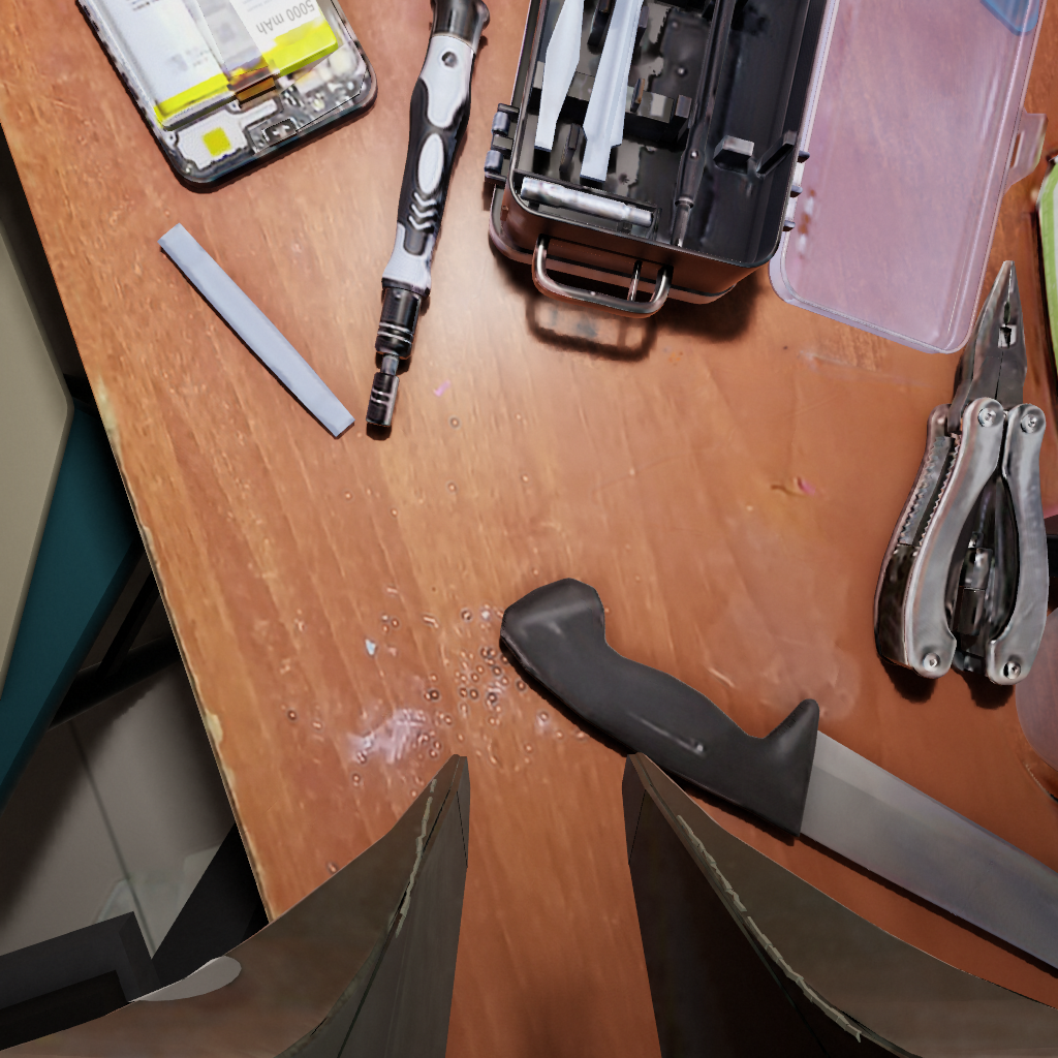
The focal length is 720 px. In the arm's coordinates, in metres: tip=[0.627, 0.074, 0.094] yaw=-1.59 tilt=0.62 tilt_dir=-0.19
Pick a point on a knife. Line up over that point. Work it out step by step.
Knife: pixel (800, 799)
Where the gripper would land: (492, 608)
Gap right in the picture: about 0.112 m
Gap up in the picture: about -0.071 m
Picture right, in the arm's axes = (cos(yaw), sin(yaw)) = (cos(-1.59), sin(-1.59)) = (-0.019, -1.000)
Picture up, in the arm's axes = (-sin(yaw), cos(yaw)) = (1.000, -0.019)
Move = gap right * picture right + gap up * picture up = 0.112 * (-0.019, -1.000) + (-0.071) * (1.000, -0.019) = (-0.073, -0.111) m
Target = tip + move = (0.627, 0.074) + (-0.073, -0.111) = (0.554, -0.037) m
Length of the move = sqrt((-0.073)^2 + (-0.111)^2) = 0.133 m
Lined up to begin with (within 0.02 m)? 0.133 >= 0.02, so no
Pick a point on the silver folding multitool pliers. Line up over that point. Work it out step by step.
Silver folding multitool pliers: pixel (956, 495)
Where the gripper would land: (492, 608)
Gap right in the picture: about 0.164 m
Gap up in the picture: about 0.041 m
Picture right, in the arm's axes = (cos(yaw), sin(yaw)) = (cos(-1.59), sin(-1.59)) = (-0.019, -1.000)
Picture up, in the arm's axes = (-sin(yaw), cos(yaw)) = (1.000, -0.019)
Move = gap right * picture right + gap up * picture up = 0.164 * (-0.019, -1.000) + 0.041 * (1.000, -0.019) = (0.038, -0.165) m
Target = tip + move = (0.627, 0.074) + (0.038, -0.165) = (0.665, -0.091) m
Length of the move = sqrt(0.038^2 + (-0.165)^2) = 0.169 m
Lined up to begin with (within 0.02 m)? 0.169 >= 0.02, so no
